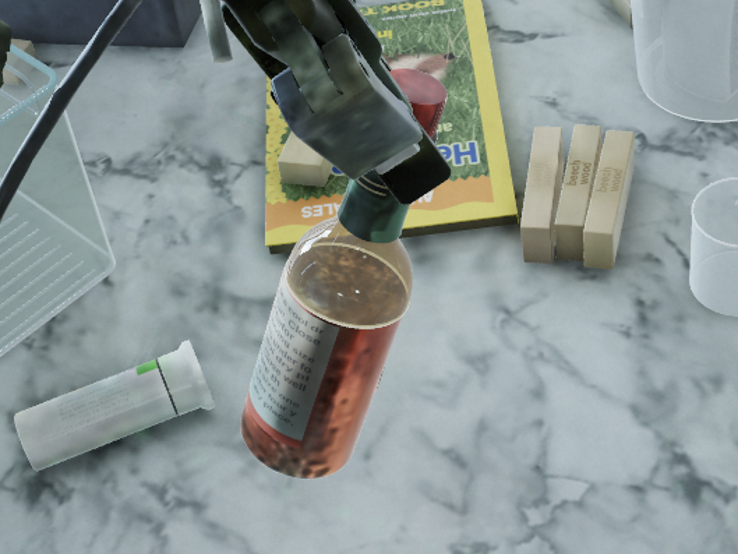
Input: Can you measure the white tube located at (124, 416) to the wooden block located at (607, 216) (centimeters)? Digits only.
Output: 25.1
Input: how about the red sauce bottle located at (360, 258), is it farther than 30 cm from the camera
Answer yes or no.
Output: yes
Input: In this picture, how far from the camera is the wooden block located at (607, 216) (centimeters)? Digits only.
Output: 72.2
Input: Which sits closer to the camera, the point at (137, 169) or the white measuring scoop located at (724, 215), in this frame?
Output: white measuring scoop located at (724, 215)
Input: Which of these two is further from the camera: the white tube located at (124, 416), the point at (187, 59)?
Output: point at (187, 59)
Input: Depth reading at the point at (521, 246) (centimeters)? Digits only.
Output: 75.1
